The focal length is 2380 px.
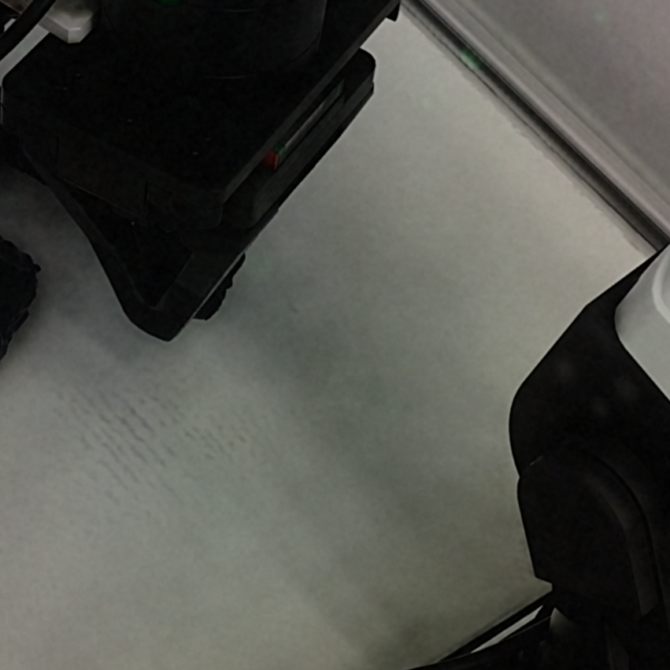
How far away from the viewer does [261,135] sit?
59.2 cm

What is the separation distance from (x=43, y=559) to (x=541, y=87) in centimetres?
27.7

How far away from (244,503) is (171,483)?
0.072ft

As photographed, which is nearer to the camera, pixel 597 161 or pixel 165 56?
pixel 165 56

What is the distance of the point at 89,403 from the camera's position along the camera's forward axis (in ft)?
2.29

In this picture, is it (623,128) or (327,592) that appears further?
(623,128)

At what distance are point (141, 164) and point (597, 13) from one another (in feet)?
0.93

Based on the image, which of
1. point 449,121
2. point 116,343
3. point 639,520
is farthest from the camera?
point 449,121

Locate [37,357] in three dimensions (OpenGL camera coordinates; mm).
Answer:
(-88, -7, -704)

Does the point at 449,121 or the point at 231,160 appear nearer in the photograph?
the point at 231,160

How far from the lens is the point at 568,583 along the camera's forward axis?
541 millimetres

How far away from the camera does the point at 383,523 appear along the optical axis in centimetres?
68.8

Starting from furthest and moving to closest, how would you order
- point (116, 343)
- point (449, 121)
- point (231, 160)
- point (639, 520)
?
1. point (449, 121)
2. point (116, 343)
3. point (231, 160)
4. point (639, 520)

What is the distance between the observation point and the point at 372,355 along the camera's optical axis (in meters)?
0.73

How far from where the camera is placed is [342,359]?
2.373ft

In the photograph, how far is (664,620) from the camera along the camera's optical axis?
1.746ft

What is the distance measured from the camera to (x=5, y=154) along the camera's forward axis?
2.414ft

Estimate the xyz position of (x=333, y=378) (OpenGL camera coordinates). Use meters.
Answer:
(0.000, -0.013, -0.718)

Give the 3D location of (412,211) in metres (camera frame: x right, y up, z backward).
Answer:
(0.025, 0.040, -0.766)

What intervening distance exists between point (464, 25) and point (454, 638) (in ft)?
0.88

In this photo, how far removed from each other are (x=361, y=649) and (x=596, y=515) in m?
0.16

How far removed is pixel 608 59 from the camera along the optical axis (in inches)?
32.53

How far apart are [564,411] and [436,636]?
0.15 metres
